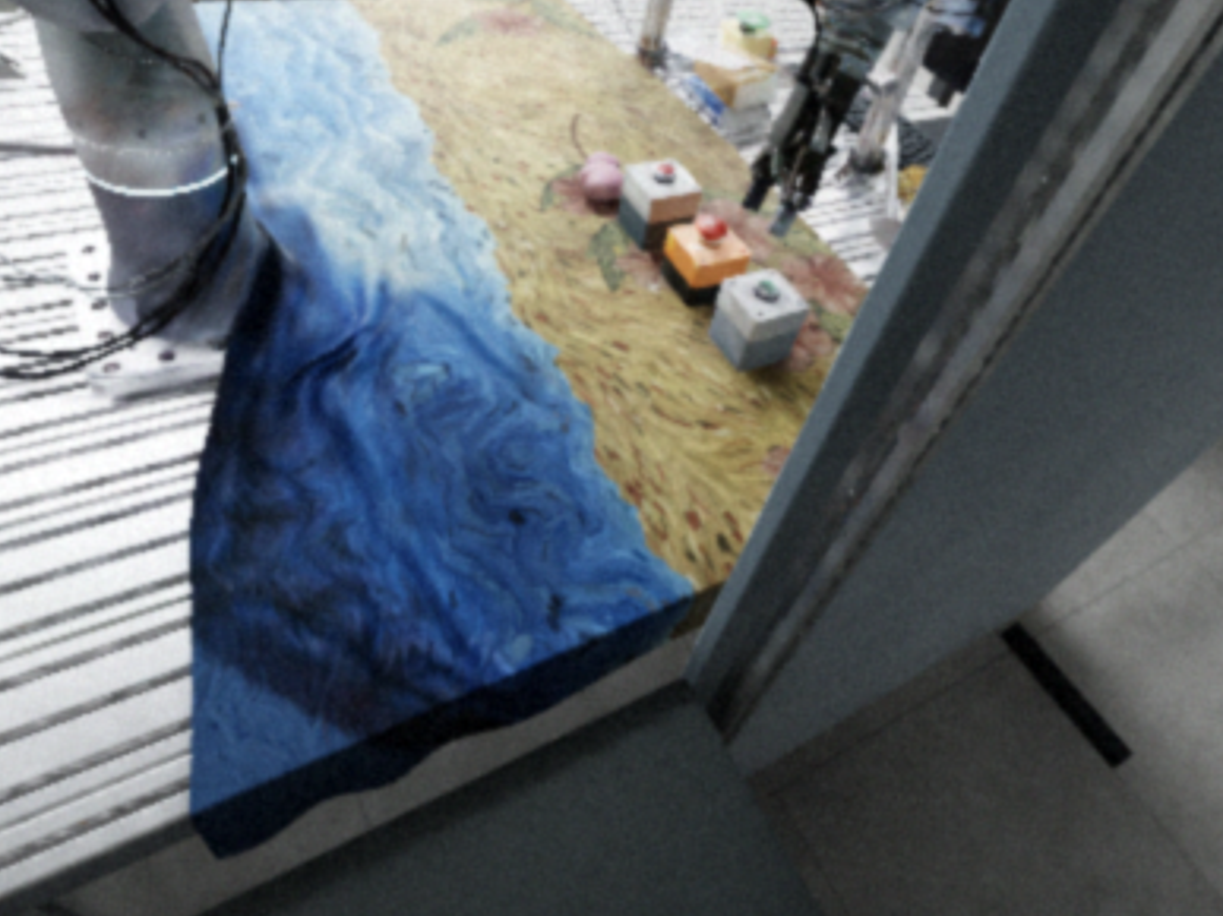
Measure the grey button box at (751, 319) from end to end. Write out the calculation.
Real size ≈ 11.6 cm
Opposite edges: (708, 333), (808, 303)
Apparent size = √((808 − 708)² + (333 − 303)²) = 104 px
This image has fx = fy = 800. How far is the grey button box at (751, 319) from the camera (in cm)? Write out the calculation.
Distance = focal length × real size ÷ apparent size = 800 × 11.6 ÷ 104 = 89.2 cm
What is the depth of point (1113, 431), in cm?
84.3
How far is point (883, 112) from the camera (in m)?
1.125
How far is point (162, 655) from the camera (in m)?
0.589
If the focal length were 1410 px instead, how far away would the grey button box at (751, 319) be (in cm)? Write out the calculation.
Distance = focal length × real size ÷ apparent size = 1410 × 11.6 ÷ 104 = 157.3 cm
